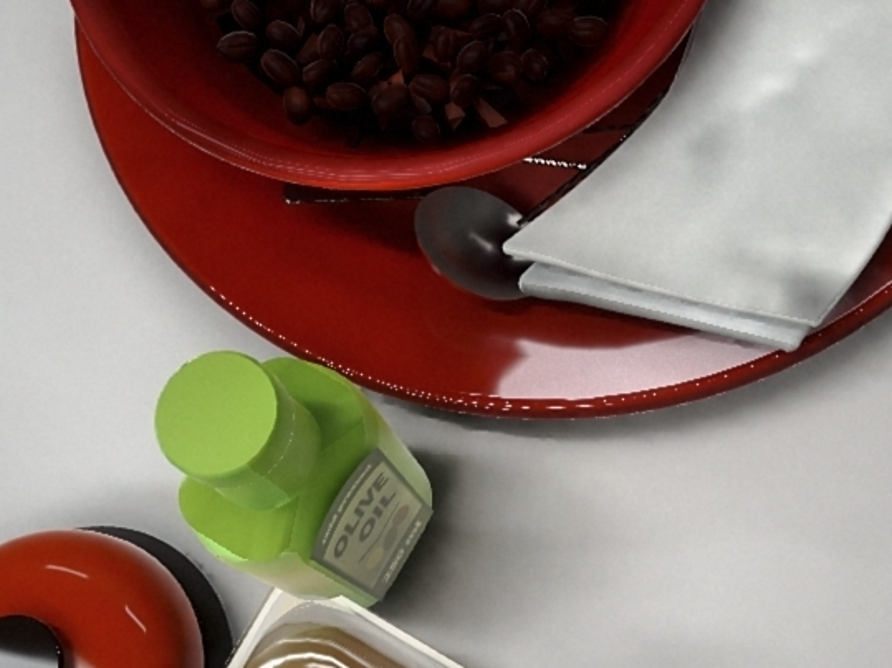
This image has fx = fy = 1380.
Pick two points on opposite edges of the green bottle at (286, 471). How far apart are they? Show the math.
Physical size ≈ 4.0 cm
Endpoints: (237, 570), (337, 372)
Size in the image = √((337 − 237)² + (570 − 372)²) = 222 px
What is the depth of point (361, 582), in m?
0.296
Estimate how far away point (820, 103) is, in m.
0.314
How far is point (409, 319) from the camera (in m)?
0.330
